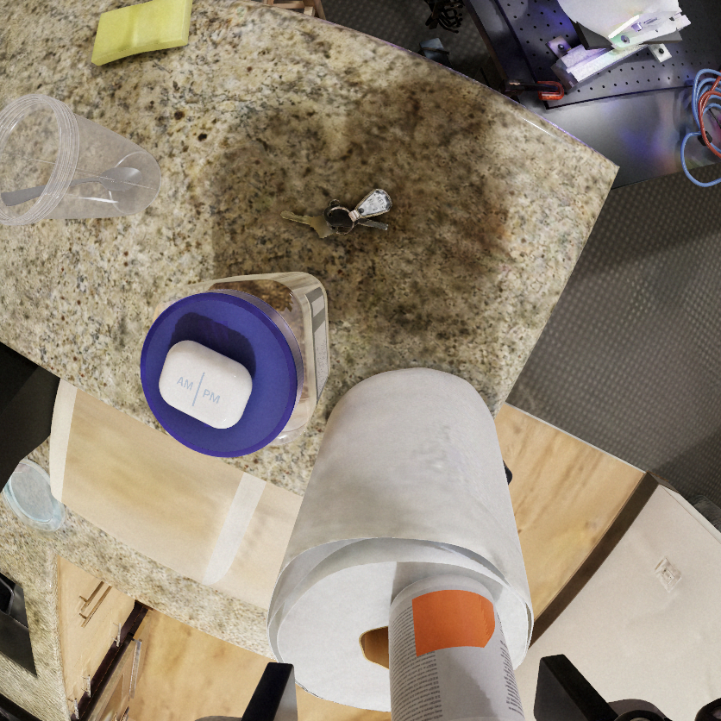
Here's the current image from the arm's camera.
i need the depth for the white pill bottle near (x=454, y=719)
[meters] Format: JSON
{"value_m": 0.107}
ok so the white paper towel roll near (x=372, y=507) and the clear jar near (x=299, y=302), which one is further away from the camera in this shot
Format: JSON
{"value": "clear jar"}
Work out how far the point at (x=500, y=467) is from the camera's viewpoint. [meters] Format: JSON
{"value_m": 0.323}
Is the keychain near (x=350, y=216) located more distant from the camera compared to the pill box near (x=183, y=373)? Format: JSON
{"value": true}
Can you tell how far the clear tall plastic cup near (x=54, y=159) is from the camera in meters? Format: JSON
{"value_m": 0.319}
Please identify which of the point at (x=501, y=507) and the yellow sponge near (x=129, y=34) is nearest the camera. Format: JSON
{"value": "point at (x=501, y=507)"}
Which is at less depth: the point at (x=266, y=703) or the point at (x=307, y=9)? Format: JSON
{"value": "point at (x=266, y=703)"}
Okay, how far behind the point at (x=479, y=473) does the point at (x=551, y=170) sit in meters? Format: JSON
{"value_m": 0.132}
